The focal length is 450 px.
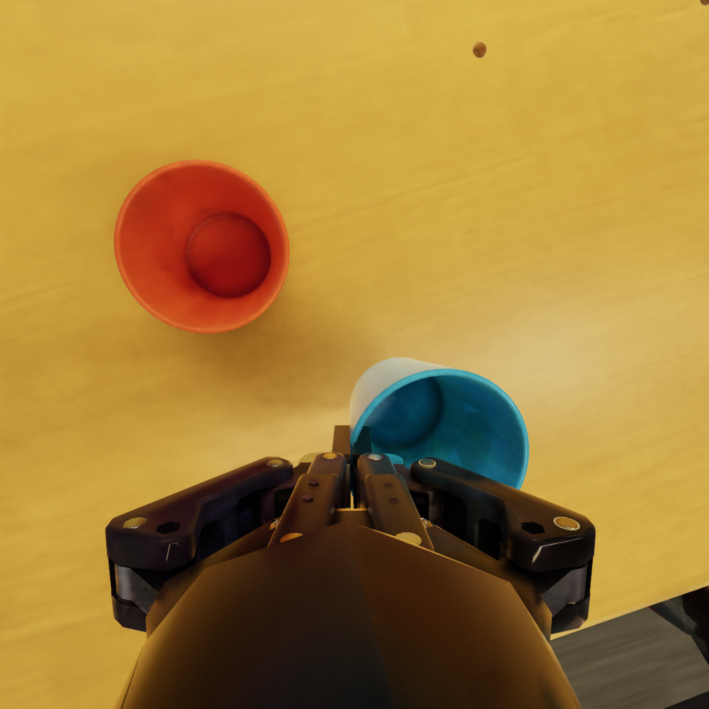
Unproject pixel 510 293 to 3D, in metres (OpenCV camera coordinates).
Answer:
(0.110, -0.043, 0.318)

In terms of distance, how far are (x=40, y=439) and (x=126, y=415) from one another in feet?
0.185

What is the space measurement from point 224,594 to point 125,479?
0.928 ft

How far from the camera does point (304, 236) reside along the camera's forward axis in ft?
0.962

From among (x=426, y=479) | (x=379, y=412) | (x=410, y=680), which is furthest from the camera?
(x=379, y=412)

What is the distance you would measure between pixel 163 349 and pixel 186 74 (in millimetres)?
168

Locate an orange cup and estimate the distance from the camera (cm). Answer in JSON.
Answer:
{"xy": [206, 249], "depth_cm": 28.2}

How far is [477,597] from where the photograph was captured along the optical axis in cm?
6.4

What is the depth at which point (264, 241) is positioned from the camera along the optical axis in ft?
0.936

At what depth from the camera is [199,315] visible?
234 millimetres

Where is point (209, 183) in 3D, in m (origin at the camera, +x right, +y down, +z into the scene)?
(-0.072, -0.085, 0.224)

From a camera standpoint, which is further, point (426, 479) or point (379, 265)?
point (379, 265)

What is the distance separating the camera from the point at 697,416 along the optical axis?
35.5cm

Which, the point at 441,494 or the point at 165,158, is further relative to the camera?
the point at 165,158

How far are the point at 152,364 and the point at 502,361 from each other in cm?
24.1

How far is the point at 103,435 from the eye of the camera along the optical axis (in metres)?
0.299

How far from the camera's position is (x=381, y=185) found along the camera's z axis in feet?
0.963

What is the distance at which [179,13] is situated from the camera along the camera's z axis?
0.262 meters
